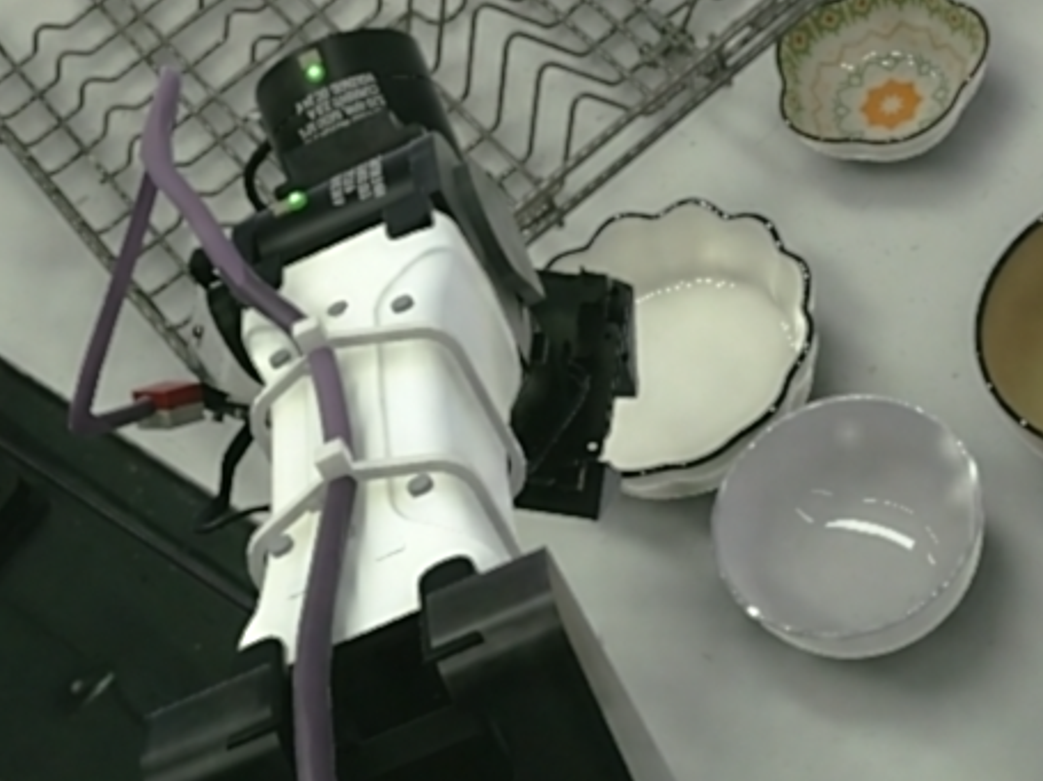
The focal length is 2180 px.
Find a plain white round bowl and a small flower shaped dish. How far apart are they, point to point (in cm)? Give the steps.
Plain white round bowl: pixel (853, 475), depth ≈ 92.7 cm
Small flower shaped dish: pixel (849, 88), depth ≈ 102.6 cm
Offset across the image ≈ 19.3 cm
Depth offset = 102.6 - 92.7 = 9.9 cm
Straight-line distance = sqrt(offset across the image^2 + depth offset^2) = sqrt(19.3^2 + 9.9^2) = 21.7 cm
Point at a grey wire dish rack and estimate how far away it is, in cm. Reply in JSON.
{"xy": [711, 65], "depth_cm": 100.3}
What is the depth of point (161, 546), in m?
1.062
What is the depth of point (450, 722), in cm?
42.1
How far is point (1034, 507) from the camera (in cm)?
91.4
